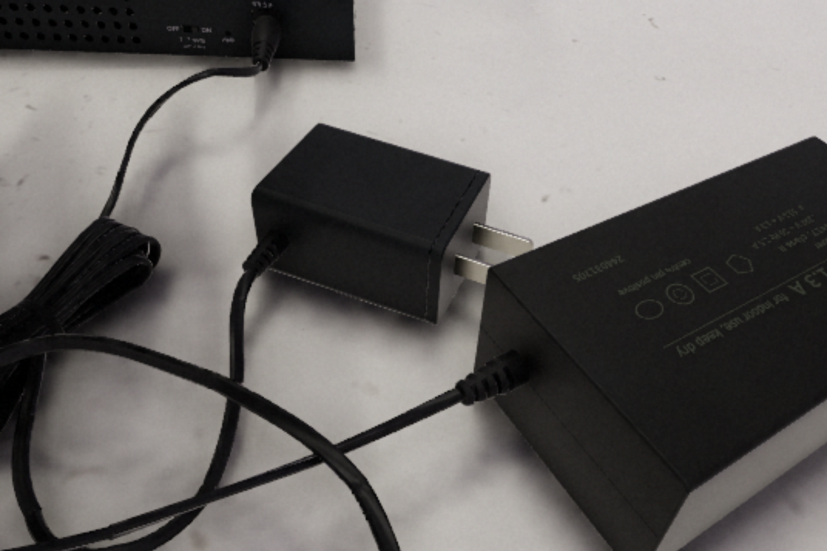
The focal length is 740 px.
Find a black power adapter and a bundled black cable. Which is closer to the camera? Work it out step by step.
Black power adapter: at (719, 352), depth ≈ 13.8 cm
Bundled black cable: at (76, 283), depth ≈ 16.6 cm
Depths: 13.8 < 16.6
Closer: black power adapter
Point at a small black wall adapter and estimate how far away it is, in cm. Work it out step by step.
Pixel: (429, 216)
Opposite edges: (253, 190), (478, 250)
Size in pixels = √((478 - 253)² + (250 - 190)²) = 233 px
Physical size ≈ 5.7 cm
Distance = focal length × physical size / size in pixels = 740 × 5.7 / 233 = 18.1 cm
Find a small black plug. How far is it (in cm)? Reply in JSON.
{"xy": [264, 48], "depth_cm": 23.6}
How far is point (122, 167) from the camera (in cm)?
19.8
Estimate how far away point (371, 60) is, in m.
0.270
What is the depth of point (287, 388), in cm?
16.6
